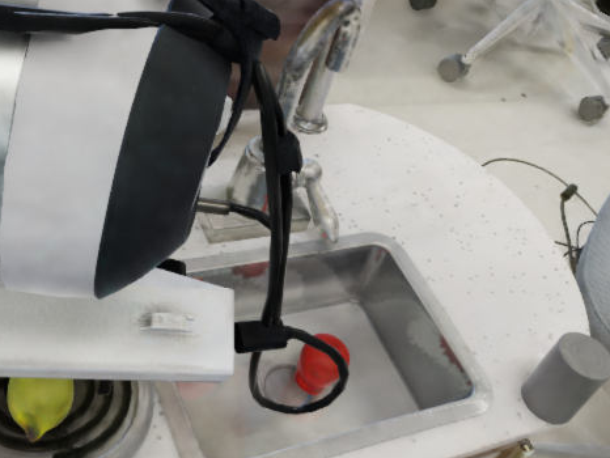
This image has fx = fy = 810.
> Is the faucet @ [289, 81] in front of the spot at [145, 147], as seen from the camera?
no
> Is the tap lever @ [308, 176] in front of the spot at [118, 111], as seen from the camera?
no
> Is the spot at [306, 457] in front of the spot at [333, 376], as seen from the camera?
yes
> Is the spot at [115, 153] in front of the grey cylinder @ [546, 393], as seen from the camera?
yes
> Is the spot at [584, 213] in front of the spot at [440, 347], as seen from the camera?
no
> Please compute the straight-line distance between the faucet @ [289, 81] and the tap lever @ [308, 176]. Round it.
~4 inches
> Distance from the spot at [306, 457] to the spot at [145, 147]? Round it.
~15 inches
